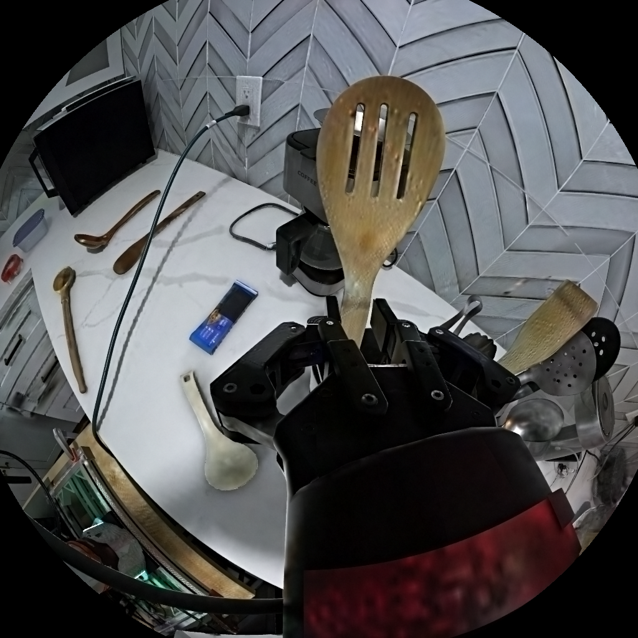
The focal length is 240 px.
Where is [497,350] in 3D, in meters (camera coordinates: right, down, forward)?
(0.416, 0.073, 0.457)

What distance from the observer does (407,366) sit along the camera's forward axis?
3.73 inches

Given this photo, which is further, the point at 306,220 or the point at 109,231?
the point at 109,231

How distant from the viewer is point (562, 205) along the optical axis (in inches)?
7.83

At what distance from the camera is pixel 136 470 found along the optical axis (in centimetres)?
25.1

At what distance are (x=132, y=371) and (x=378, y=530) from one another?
44.2 centimetres

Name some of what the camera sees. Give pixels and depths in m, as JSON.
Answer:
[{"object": "black appliance", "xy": [126, 132], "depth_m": 0.424}, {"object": "slotted wooden spoon", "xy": [366, 219], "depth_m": 0.121}, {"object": "wooden spatula", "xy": [529, 343], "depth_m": 0.175}, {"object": "cream serving spoon", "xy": [231, 462], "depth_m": 0.291}]

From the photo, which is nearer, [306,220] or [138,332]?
[306,220]

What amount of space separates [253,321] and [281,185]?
1.133 ft

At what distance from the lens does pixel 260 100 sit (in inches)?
13.59

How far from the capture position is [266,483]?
288 millimetres

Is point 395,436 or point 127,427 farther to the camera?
point 127,427

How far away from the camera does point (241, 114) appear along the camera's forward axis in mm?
364

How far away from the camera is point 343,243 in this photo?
13.0 centimetres

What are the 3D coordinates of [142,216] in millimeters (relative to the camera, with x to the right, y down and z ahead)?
(-458, -266, 474)

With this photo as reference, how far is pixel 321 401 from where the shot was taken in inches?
3.11

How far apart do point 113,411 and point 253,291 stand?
1.092 feet

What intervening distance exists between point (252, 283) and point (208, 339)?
13.4 cm
